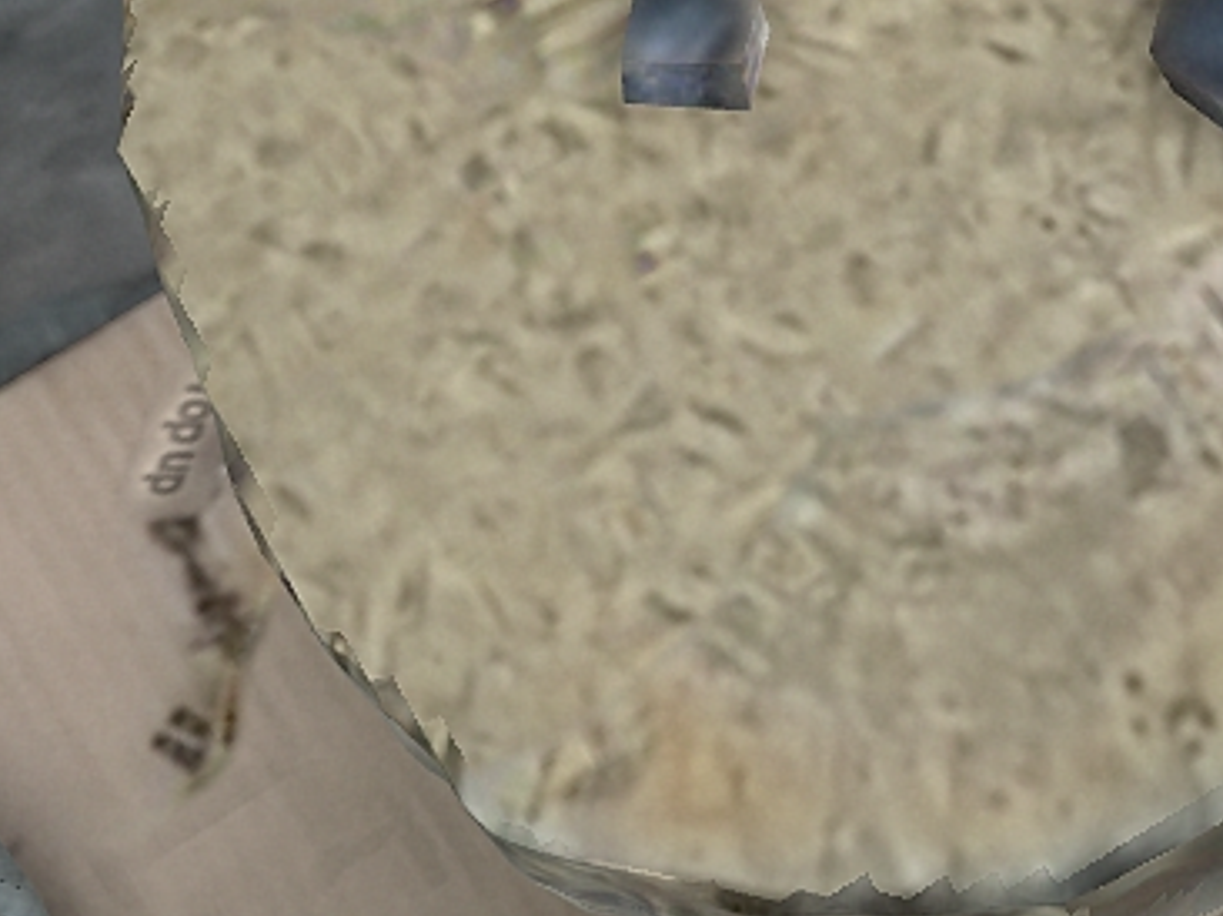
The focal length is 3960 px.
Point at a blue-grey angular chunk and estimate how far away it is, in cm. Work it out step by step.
Position in the image: (710, 65)
Endpoints: (631, 5), (765, 13)
Span in the image = √((765 - 631)² + (13 - 5)²) = 134 px
True span ≈ 2.7 cm
Distance = focal length × true span / span in the image = 3960 × 2.7 / 134 = 79.8 cm
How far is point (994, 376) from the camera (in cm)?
75.7
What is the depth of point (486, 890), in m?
0.956
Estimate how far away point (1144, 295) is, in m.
0.762
